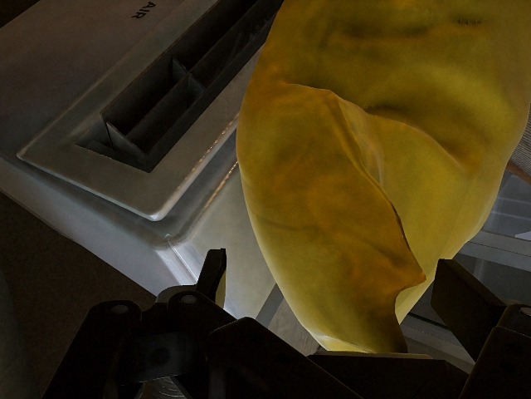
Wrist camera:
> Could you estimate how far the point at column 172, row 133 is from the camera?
31.6 cm
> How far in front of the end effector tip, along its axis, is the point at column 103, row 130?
18.1 cm
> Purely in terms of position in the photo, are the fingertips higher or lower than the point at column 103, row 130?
lower
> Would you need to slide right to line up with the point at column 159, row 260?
no
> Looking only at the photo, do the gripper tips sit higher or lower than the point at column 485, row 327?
higher
